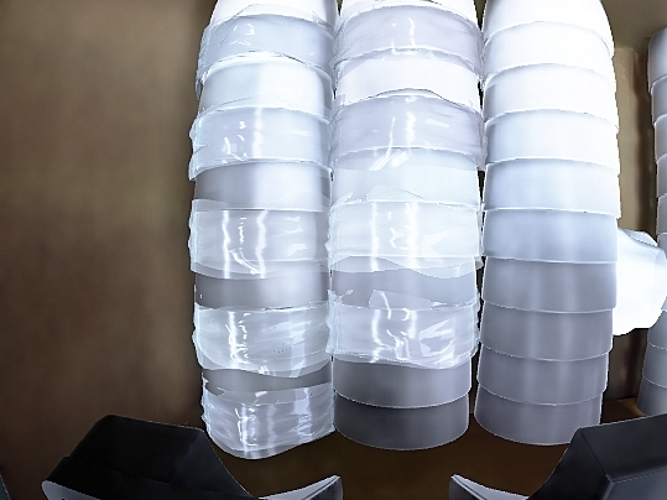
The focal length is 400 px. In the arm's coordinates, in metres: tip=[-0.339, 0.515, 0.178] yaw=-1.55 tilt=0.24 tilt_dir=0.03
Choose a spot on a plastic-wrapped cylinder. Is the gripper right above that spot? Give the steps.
Plastic-wrapped cylinder: at (251, 125)
Spot straight below the gripper: (396, 370)
Error right in the image ≈ -0.096 m
Error up in the image ≈ 0.169 m
Image right, in the arm's axes = (cos(yaw), sin(yaw)) = (cos(-1.55), sin(-1.55)) = (0.021, -1.000)
Image up, in the arm's axes = (-sin(yaw), cos(yaw)) = (1.000, 0.021)
Move = error right × image right + error up × image up = -0.096 × (0.021, -1.000) + 0.169 × (1.000, 0.021) = (0.167, 0.100) m
Goal = tip + move = (-0.339, 0.515) + (0.167, 0.100) = (-0.172, 0.615) m
Length of the move = √(0.167² + 0.100²) = 0.195 m
Lined up (within 0.02 m)? 0.195 ≥ 0.02, so no
